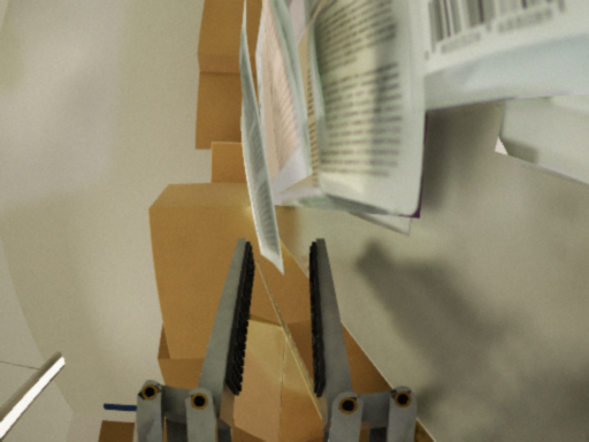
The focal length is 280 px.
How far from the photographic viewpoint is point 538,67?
0.03 meters

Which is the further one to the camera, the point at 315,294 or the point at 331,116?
the point at 315,294

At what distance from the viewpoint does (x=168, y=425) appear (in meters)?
0.09

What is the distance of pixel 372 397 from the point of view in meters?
0.08

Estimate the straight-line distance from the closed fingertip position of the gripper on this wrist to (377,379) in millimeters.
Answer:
235

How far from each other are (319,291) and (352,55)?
0.09 m

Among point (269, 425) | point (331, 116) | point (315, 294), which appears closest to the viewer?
point (331, 116)

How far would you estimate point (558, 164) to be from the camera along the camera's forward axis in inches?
1.37

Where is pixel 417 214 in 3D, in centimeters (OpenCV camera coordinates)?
(2.8, -0.1, 6.0)

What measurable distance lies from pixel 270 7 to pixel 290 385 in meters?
0.48

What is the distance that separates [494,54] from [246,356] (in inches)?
19.21

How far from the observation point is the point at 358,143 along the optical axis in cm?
7.9

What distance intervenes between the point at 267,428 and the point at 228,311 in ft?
1.76

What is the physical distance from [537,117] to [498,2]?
0.90 inches

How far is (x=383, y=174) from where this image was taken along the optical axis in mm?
71

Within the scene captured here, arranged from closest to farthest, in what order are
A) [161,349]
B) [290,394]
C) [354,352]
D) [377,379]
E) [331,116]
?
[331,116] < [377,379] < [354,352] < [290,394] < [161,349]

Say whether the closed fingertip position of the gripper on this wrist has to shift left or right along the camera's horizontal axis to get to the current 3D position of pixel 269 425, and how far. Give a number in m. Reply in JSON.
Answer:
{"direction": "left", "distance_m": 0.043}

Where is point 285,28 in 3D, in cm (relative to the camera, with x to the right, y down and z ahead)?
(-0.3, -6.8, 8.4)

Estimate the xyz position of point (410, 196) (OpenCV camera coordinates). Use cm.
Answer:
(2.7, -0.6, 6.3)

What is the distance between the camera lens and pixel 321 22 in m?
0.09

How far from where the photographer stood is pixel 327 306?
111mm

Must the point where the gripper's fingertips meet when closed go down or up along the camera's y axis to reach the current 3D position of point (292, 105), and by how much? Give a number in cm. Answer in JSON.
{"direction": "up", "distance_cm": 6.1}

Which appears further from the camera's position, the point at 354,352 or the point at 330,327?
the point at 354,352

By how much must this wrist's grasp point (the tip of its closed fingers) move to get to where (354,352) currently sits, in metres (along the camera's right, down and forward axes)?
(0.083, 0.148, 0.179)

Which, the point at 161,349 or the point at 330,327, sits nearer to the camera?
the point at 330,327

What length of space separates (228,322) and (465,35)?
117mm

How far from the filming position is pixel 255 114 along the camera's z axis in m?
0.12
